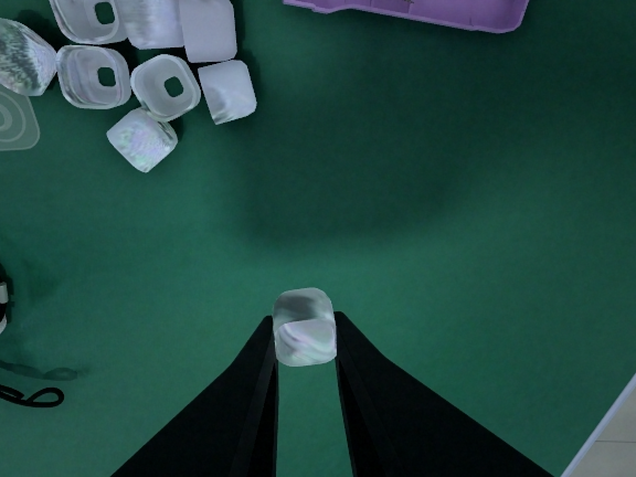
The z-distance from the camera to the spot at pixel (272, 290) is 0.184 m.
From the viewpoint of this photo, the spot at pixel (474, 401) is 0.243 m away.
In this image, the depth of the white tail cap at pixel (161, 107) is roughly 0.135 m.
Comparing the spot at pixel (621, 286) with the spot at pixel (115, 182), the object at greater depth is the spot at pixel (621, 286).
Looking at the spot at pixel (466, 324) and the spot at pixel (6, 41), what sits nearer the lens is the spot at pixel (6, 41).
